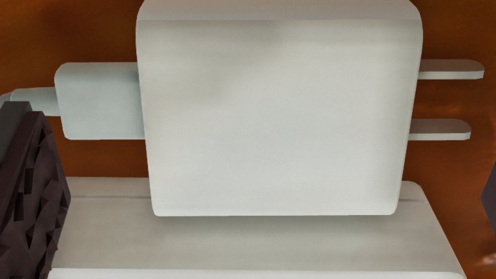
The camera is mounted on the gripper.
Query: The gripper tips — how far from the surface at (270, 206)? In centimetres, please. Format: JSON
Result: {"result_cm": 2.0}
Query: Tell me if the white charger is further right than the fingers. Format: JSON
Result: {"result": false}
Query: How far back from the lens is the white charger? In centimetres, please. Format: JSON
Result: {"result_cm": 9.1}
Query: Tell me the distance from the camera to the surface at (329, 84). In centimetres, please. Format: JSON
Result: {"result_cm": 9.1}
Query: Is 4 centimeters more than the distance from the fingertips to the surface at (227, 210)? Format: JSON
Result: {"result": true}
